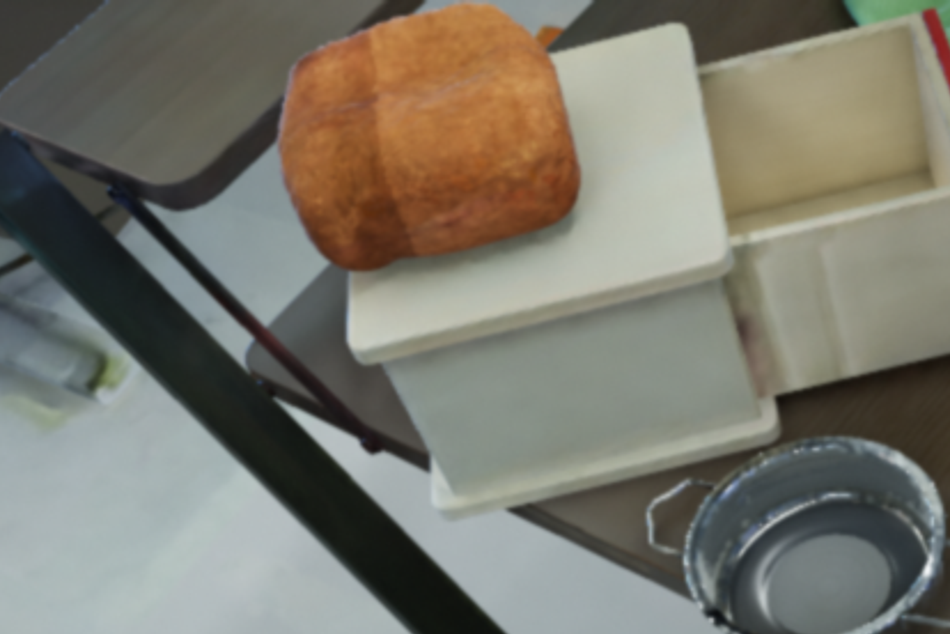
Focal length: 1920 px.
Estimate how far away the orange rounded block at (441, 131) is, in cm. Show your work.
Physical size ≈ 11.0 cm
Opposite edges: (280, 170), (564, 102)
Size in pixels = sqrt((564 - 280)^2 + (170 - 102)^2) = 292 px
Depth = focal length * physical size / size in pixels = 1920 * 11.0 / 292 = 72.3 cm
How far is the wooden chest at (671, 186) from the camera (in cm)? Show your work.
Physical size ≈ 18.1 cm
Opposite edges: (633, 33), (737, 451)
Size in pixels = sqrt((737 - 633)^2 + (451 - 33)^2) = 431 px
Depth = focal length * physical size / size in pixels = 1920 * 18.1 / 431 = 80.6 cm
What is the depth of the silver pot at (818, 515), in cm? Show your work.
Physical size ≈ 9.8 cm
Opposite edges: (700, 607), (942, 503)
Size in pixels = sqrt((942 - 700)^2 + (607 - 503)^2) = 263 px
Depth = focal length * physical size / size in pixels = 1920 * 9.8 / 263 = 71.5 cm
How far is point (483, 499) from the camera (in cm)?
80.0
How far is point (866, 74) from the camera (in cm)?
81.7
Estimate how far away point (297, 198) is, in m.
0.713
